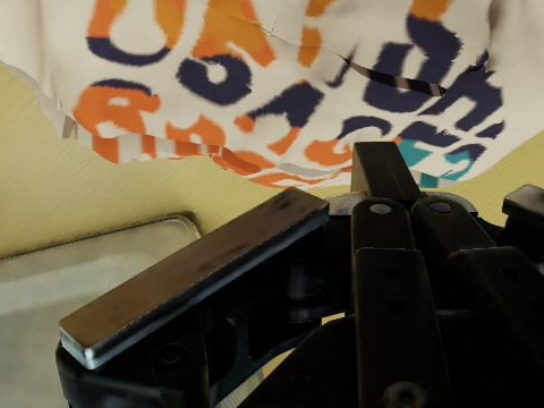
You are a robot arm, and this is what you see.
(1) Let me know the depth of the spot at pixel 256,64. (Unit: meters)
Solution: 0.212
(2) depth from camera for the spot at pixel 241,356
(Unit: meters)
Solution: 0.115
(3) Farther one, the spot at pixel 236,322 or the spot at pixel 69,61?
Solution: spot at pixel 69,61
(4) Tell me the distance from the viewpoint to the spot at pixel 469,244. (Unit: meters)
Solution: 0.113
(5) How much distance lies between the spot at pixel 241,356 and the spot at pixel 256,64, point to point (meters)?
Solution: 0.125
